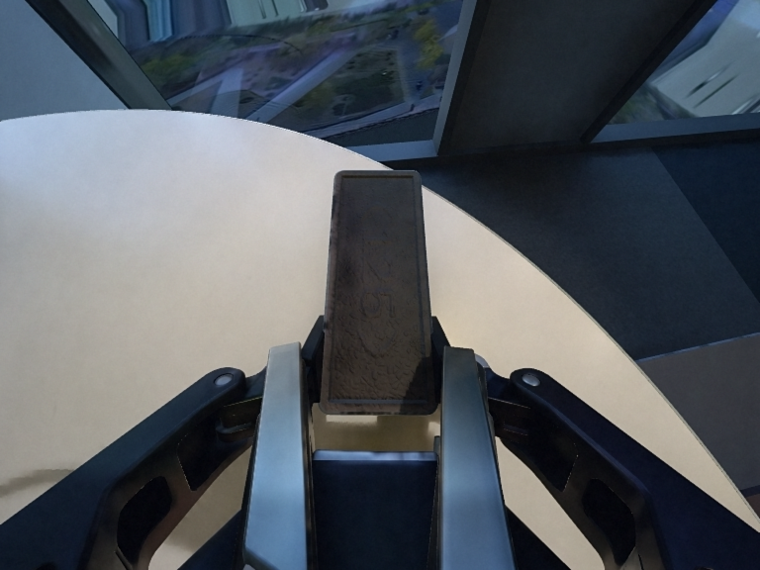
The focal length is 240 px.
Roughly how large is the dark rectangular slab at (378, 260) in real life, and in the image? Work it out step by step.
Physical span ≈ 12.4 cm
Opposite edges: (378, 170), (378, 415)
Span in pixels = 415 - 170 = 245 px
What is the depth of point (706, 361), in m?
0.344
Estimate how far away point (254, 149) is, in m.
0.210
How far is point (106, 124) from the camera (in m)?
0.223
